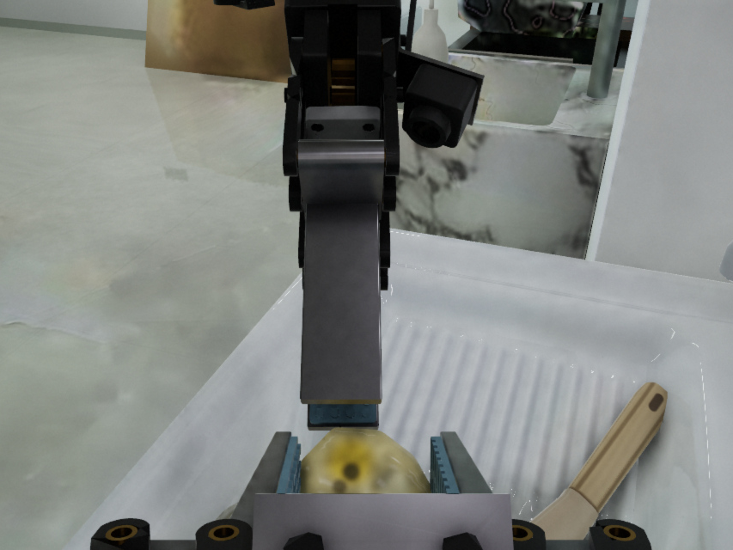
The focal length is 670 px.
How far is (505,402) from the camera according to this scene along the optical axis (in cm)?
61.0

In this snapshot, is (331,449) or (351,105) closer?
(331,449)

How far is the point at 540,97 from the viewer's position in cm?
133.6

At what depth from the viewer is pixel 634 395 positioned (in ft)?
1.907

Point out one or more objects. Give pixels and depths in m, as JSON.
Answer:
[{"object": "beige frying pan", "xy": [626, 446], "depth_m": 0.548}]

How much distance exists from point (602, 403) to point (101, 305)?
1.706 meters

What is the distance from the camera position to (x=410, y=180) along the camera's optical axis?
1079 mm

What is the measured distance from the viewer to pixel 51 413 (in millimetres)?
1587

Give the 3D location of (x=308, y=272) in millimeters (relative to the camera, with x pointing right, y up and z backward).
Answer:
(-18, 1, -208)

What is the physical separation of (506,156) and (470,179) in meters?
0.067

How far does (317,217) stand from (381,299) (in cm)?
49.1

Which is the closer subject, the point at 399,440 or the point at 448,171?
the point at 399,440

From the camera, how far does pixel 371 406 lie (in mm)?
223

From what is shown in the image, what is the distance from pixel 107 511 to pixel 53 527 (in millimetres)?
1065

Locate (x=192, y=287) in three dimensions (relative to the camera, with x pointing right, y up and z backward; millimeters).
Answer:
(-542, -39, -2079)

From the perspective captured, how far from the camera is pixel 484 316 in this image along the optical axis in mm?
677

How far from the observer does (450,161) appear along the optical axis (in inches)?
40.88
